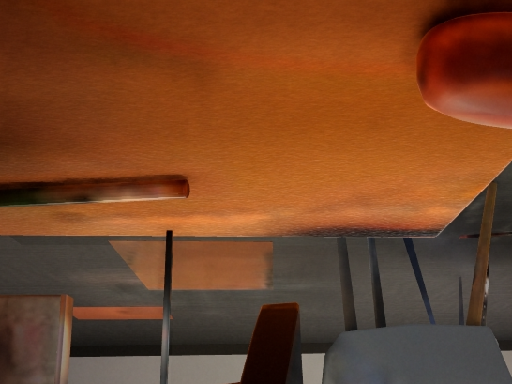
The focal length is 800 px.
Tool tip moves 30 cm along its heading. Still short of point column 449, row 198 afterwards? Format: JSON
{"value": false}
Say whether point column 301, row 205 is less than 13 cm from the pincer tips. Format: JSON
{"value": false}
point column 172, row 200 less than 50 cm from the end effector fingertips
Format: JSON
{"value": true}
